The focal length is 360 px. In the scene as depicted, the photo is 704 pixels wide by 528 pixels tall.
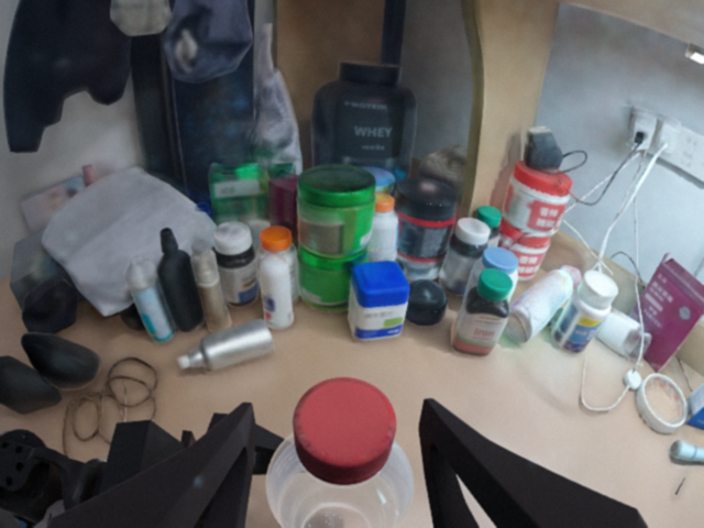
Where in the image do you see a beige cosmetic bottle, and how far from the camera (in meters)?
(201,265), 0.378 meters

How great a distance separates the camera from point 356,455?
0.089m

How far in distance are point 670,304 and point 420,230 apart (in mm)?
401

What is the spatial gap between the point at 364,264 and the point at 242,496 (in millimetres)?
358

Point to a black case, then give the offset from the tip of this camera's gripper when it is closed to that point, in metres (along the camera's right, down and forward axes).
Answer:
(75, 369), offset (-0.306, 0.068, 0.198)

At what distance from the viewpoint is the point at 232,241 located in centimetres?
41.9

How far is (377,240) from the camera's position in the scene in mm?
495

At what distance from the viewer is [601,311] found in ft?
1.265

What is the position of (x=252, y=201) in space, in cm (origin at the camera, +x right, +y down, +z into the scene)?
(-15.3, -9.6, 53.2)

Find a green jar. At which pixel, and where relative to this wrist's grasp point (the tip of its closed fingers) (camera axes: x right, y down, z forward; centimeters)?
[336,208], offset (-1.3, -11.1, 28.6)

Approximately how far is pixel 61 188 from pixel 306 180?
1.604 ft

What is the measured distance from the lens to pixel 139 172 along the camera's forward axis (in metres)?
0.574

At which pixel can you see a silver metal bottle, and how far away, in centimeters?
[234, 340], 39.3 centimeters

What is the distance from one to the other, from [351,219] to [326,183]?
0.053 m

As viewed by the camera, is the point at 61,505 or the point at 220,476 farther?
the point at 61,505

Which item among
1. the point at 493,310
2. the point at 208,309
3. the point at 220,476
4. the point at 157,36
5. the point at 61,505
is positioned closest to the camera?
the point at 220,476

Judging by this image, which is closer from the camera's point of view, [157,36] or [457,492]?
[457,492]

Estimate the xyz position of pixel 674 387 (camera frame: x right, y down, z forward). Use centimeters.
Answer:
(48.0, 18.4, 35.7)

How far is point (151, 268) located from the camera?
368mm

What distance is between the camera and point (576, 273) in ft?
1.685

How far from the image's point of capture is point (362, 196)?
1.301 feet
